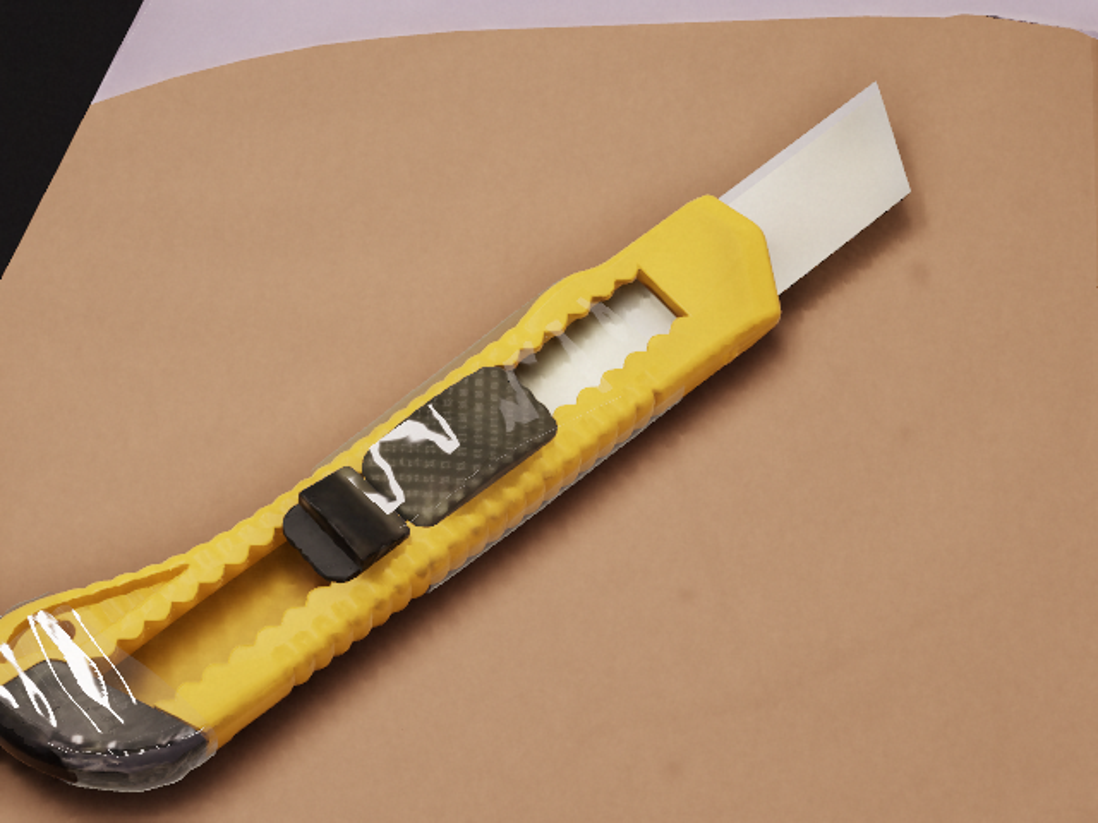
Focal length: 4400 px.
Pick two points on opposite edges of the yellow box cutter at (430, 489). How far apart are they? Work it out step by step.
True size: about 15.0 cm
Opposite edges: (4, 749), (891, 208)
Apparent size = sqrt((891 - 4)^2 + (749 - 208)^2) = 1039 px
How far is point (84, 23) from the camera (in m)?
0.22
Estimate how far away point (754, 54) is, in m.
0.65
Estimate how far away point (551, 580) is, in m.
0.60
